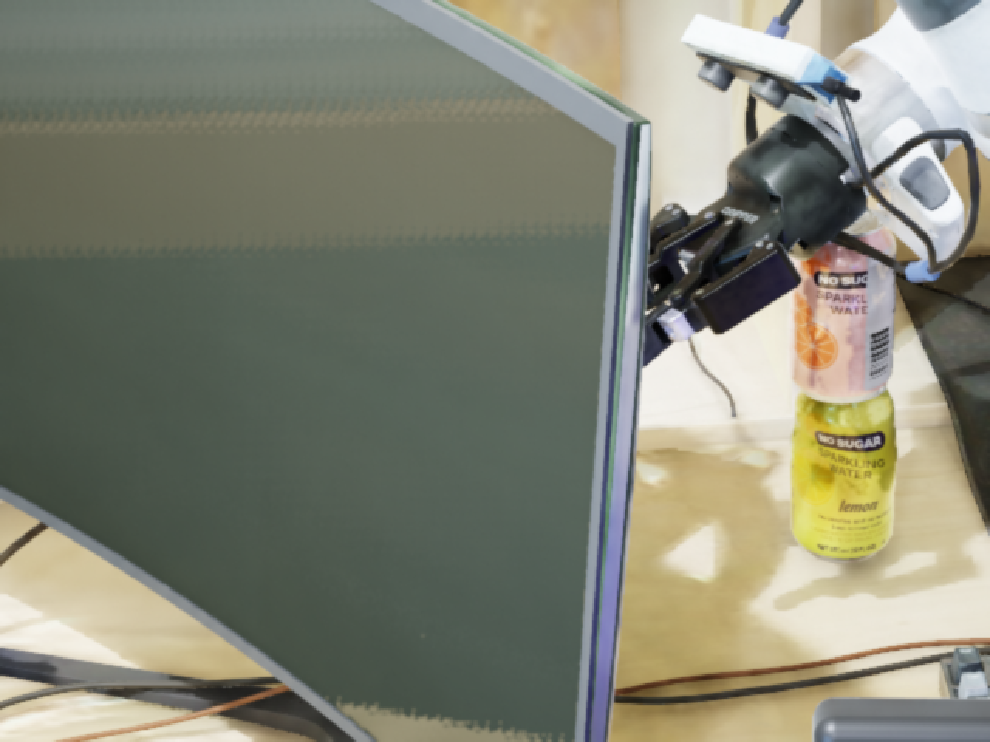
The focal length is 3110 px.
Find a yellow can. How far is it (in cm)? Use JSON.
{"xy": [863, 447], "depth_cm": 197.2}
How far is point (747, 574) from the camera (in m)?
2.015
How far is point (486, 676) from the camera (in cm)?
152.8
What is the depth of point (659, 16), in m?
2.331
